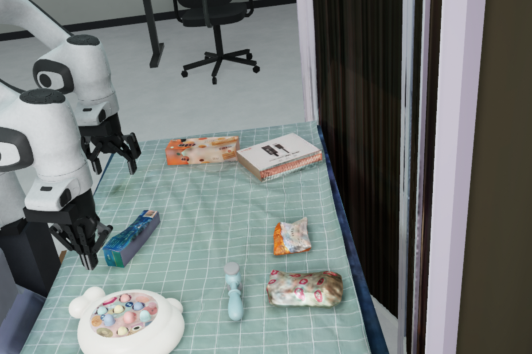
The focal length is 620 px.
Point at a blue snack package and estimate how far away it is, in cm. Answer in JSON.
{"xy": [135, 239], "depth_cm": 151.8}
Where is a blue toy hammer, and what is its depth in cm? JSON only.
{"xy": [233, 266], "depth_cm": 130.7}
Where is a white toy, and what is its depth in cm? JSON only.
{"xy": [113, 341], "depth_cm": 119.3}
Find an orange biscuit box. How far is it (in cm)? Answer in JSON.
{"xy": [223, 144], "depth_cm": 189.6}
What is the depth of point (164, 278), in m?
1.43
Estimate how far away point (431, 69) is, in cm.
103.6
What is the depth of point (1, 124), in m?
1.01
